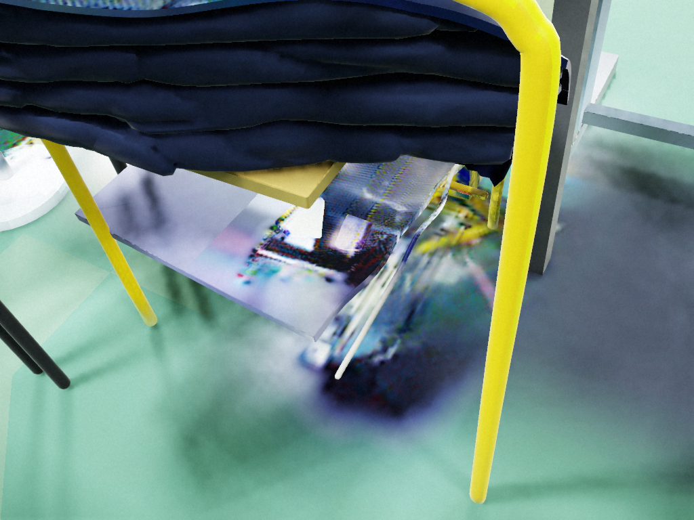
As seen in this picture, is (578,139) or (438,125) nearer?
(438,125)

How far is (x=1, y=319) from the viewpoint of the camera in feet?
3.077

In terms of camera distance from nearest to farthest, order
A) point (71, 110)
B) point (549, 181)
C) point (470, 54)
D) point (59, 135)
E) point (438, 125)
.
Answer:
1. point (470, 54)
2. point (438, 125)
3. point (71, 110)
4. point (59, 135)
5. point (549, 181)

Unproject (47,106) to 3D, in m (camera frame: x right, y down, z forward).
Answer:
(-0.276, -0.141, 0.604)

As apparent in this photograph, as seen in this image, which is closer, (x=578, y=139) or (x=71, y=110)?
(x=71, y=110)

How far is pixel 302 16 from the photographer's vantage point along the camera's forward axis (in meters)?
0.456

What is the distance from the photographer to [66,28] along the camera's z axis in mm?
487

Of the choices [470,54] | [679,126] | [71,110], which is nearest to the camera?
[470,54]

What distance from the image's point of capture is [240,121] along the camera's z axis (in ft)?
1.854

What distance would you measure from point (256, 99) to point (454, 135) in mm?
169

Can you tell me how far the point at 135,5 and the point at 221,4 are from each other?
6.4 cm

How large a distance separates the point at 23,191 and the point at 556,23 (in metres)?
1.125

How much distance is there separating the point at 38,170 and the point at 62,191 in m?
0.080

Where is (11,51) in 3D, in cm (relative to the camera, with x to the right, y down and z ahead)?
(-27.9, -17.4, 54.5)

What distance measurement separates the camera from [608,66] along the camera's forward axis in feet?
4.679

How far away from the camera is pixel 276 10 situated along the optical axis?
45.6 cm

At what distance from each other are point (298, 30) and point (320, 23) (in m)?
0.019

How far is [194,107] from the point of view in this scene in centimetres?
56.0

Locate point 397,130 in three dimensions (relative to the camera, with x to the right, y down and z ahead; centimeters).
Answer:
(4.4, -11.3, 57.0)

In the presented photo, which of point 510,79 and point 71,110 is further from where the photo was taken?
point 71,110

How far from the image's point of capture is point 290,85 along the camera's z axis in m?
0.538

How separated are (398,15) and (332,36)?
53 mm

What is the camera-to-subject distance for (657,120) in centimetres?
123.8
